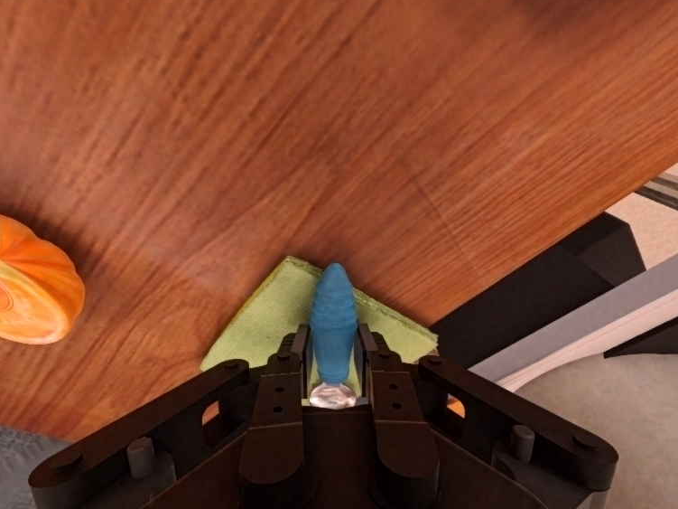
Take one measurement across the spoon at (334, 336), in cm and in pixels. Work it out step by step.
True size ≈ 2.1 cm
Edge pixels: (312, 336), (354, 336)
Apparent size = 354 − 312 = 42 px
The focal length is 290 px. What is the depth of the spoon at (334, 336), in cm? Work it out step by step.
Depth = focal length × true size / apparent size = 290 × 2.1 / 42 = 14.5 cm
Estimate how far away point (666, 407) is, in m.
0.177
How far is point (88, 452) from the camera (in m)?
0.066
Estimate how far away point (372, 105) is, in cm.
10.7
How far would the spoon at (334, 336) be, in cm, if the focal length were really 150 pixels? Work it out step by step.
Depth = focal length × true size / apparent size = 150 × 2.1 / 42 = 7.5 cm
